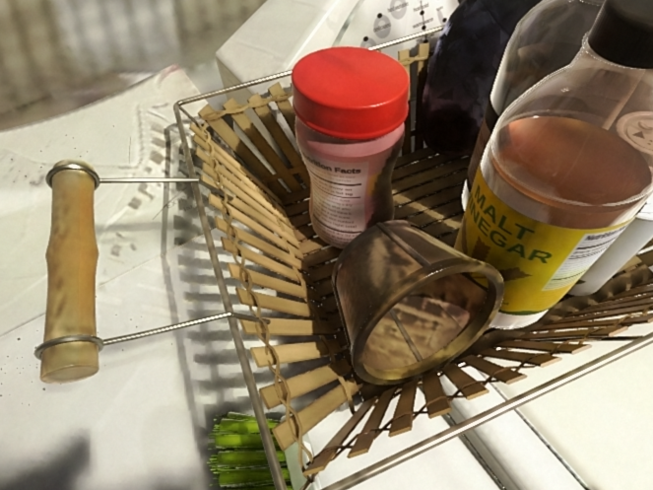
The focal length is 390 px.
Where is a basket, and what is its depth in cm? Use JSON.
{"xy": [80, 362], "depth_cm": 14.5}
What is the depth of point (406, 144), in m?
0.35
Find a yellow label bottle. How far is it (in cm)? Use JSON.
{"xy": [573, 205], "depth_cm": 15.7}
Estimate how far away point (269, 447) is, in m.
0.15
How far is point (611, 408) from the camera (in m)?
0.24
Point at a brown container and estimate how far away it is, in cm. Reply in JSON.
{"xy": [414, 284], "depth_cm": 18.3}
